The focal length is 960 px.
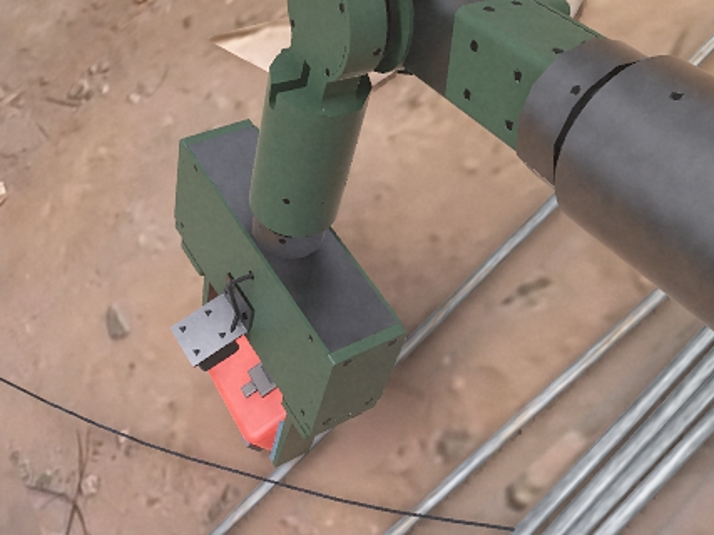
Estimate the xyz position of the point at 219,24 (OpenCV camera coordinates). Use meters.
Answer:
(-0.106, -0.188, 0.738)

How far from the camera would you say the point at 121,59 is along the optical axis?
757 mm

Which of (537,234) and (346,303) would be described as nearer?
(346,303)

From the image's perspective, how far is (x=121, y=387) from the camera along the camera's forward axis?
65.0 centimetres

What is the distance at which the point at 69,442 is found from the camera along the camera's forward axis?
2.120 ft

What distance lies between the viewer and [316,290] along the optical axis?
45.6cm

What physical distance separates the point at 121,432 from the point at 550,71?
1.431 ft

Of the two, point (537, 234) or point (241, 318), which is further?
point (537, 234)

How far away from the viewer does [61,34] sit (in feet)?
2.575

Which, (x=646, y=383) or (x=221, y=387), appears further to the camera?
(x=221, y=387)

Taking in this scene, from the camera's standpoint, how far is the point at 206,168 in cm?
49.1

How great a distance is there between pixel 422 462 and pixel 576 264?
0.152m

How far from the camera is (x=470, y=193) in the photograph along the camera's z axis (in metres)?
0.627

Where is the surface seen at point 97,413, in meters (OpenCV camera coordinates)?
(-0.175, 0.099, 0.646)

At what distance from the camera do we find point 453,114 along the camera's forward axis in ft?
2.127

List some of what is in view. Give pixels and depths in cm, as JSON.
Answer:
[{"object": "loose rebar bar", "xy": [661, 383], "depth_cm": 53.6}]

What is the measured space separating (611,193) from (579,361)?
11.62 inches

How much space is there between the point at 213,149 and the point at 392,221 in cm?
17.3
